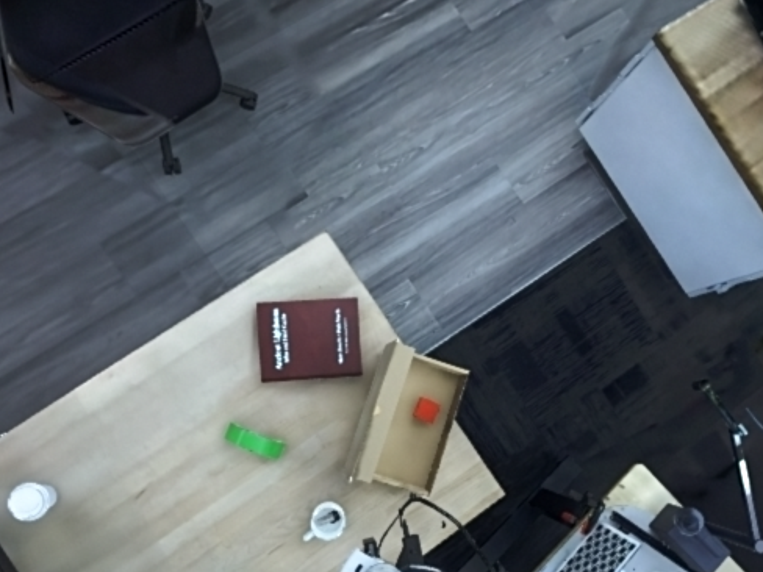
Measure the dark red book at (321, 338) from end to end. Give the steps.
Actual size ~ 24.3 cm
Endpoints: (258, 342), (359, 336)
Size in the image = sqrt((359 - 258)**2 + (342 - 336)**2) = 101 px
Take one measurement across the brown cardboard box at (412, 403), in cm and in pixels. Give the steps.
Actual size ~ 32.1 cm
Endpoints: (386, 484), (428, 358)
Size in the image = sqrt((428 - 386)**2 + (484 - 358)**2) = 133 px
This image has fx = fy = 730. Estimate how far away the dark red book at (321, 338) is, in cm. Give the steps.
Distance = focal length * actual size / size in the image = 730 * 24.3 / 101 = 175.6 cm
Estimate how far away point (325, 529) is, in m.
1.779
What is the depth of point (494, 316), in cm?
280.1
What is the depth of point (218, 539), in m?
1.738
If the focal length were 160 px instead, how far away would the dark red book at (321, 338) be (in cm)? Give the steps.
Distance = focal length * actual size / size in the image = 160 * 24.3 / 101 = 38.5 cm
